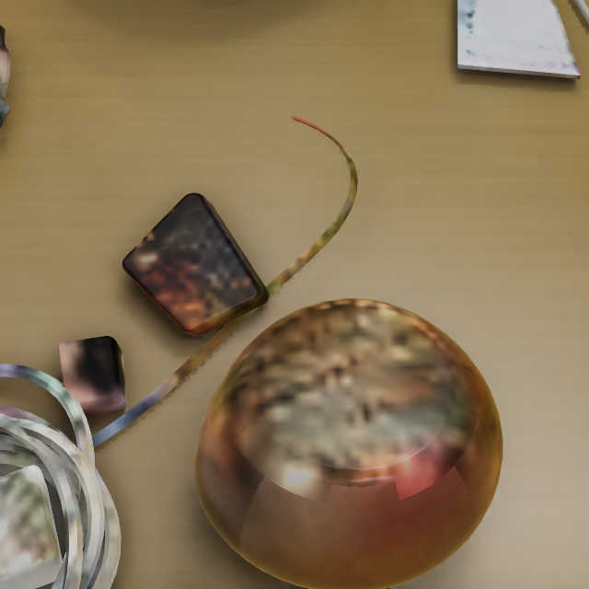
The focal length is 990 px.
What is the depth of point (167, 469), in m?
0.388
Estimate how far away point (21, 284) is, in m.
0.442
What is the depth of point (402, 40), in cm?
56.1
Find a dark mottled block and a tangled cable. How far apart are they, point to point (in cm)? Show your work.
Dark mottled block: at (189, 292), depth: about 42.6 cm
Tangled cable: at (36, 540), depth: about 34.2 cm
Gap across the image: about 9.7 cm
Depth gap = 42.6 - 34.2 = 8.4 cm
Total distance = sqrt(gap across the image^2 + depth gap^2) = sqrt(9.7^2 + 8.4^2) = 12.8 cm
